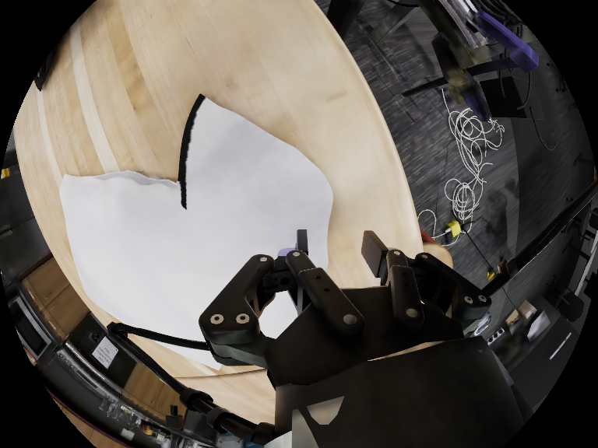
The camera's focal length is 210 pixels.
the point at (347, 186) camera range: 18.0 cm
the point at (285, 160) camera distance: 16.7 cm
the point at (365, 223) ↔ the point at (309, 394) distance: 17.4 cm
Euclidean the point at (378, 304)–the point at (285, 160): 13.1 cm
the point at (309, 394) range from camera: 3.6 cm
closer to camera (the point at (311, 89) vs the point at (365, 223)): the point at (311, 89)
camera-to-point at (378, 304) distance: 8.1 cm
the point at (431, 312) distance to camera: 7.3 cm
